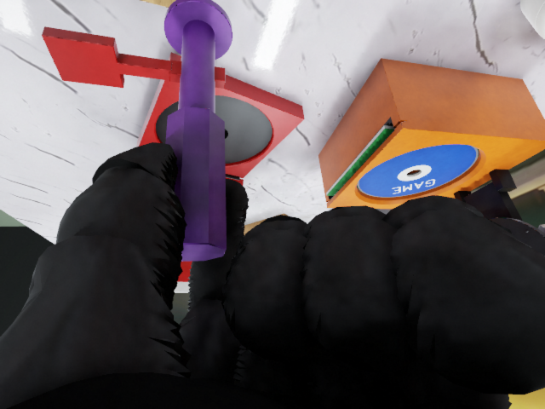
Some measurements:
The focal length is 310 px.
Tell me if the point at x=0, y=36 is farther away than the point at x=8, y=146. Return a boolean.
False
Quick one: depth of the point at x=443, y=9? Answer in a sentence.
Relative to the camera, the point at x=443, y=9 sits at a depth of 23.6cm.
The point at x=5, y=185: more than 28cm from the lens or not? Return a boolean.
True
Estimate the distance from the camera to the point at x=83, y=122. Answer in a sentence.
Looking through the camera, the point at x=83, y=122 is about 31.7cm away.
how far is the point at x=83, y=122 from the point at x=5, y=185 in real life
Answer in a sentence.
The point at x=5, y=185 and the point at x=83, y=122 sit about 20.4cm from each other.
